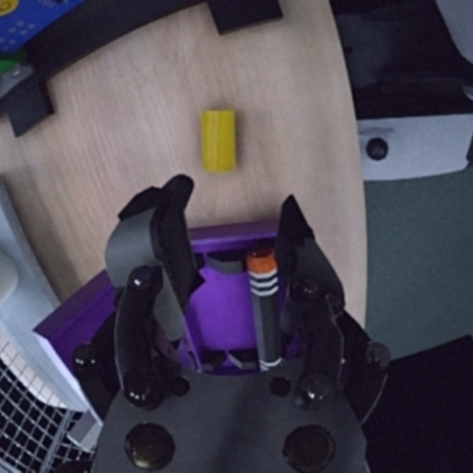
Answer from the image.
how much distance between gripper fingers and the surface at (5, 274)
(Unit: centimetres) 25.8 centimeters
what's the side-to-side gap from the fingers to the surface at (230, 0)
(Unit: centimetres) 0.4 centimeters to the left
How far into the scene is the surface at (230, 0), counting from the camera (centimetres)? 14.1 centimeters
How far do the fingertips need to slide left or right to match up with the surface at (52, 4) (centimetres)? 11.5 centimeters to the left
Compute the distance along the gripper's forward axis from the finger tips to the surface at (52, 4). (Unit: centimetres) 8.4 centimeters
